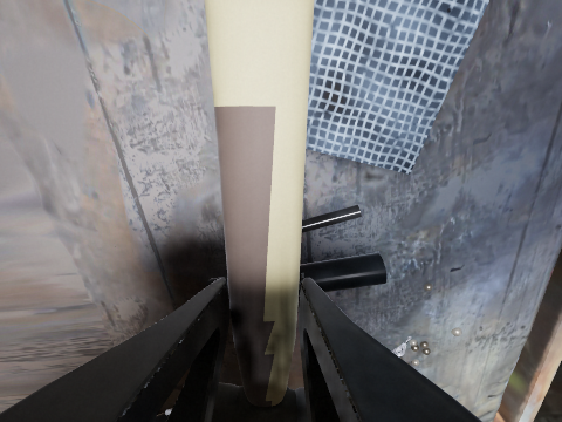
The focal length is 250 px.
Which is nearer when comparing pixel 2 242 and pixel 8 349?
pixel 2 242

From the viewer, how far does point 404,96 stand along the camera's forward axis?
0.13 metres

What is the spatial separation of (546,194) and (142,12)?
26.0 cm

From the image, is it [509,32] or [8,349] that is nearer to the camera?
[509,32]

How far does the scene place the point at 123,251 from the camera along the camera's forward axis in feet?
0.57

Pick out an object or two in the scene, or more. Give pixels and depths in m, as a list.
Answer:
- short dark rod [306, 223]: 0.160 m

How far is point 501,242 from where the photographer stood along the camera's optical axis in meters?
0.18

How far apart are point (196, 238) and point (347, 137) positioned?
0.12 m

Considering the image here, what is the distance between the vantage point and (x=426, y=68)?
0.12m

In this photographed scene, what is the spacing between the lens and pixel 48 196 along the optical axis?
15.8 centimetres

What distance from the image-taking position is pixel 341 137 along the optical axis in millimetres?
133

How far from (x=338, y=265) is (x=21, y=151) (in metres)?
0.21

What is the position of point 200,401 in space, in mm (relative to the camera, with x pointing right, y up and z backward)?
(-23, -55, -70)

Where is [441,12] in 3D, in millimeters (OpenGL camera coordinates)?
(72, 89, -113)

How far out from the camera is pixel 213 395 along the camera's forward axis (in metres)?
0.07

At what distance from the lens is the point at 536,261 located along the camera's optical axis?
0.18 meters

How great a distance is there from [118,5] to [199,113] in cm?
6.1

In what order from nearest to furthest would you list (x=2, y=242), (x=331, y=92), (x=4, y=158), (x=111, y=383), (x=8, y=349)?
(x=111, y=383) → (x=331, y=92) → (x=4, y=158) → (x=2, y=242) → (x=8, y=349)
